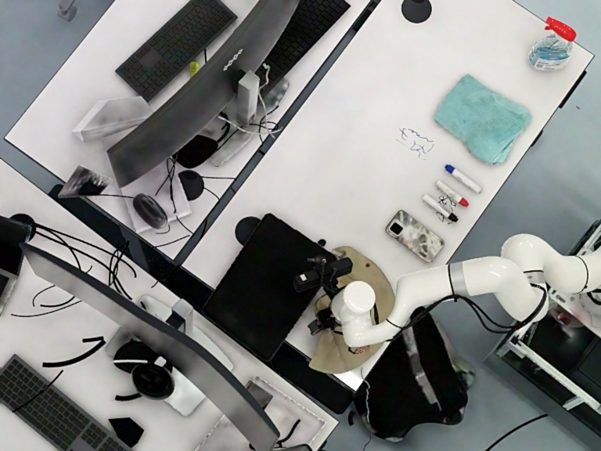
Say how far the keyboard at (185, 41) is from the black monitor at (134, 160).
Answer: Roughly 0.57 m in a straight line.
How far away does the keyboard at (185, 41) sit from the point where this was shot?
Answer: The camera is 4.48 m from the keyboard at (185, 41).
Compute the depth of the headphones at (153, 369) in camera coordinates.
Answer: 4.29 m from the camera.
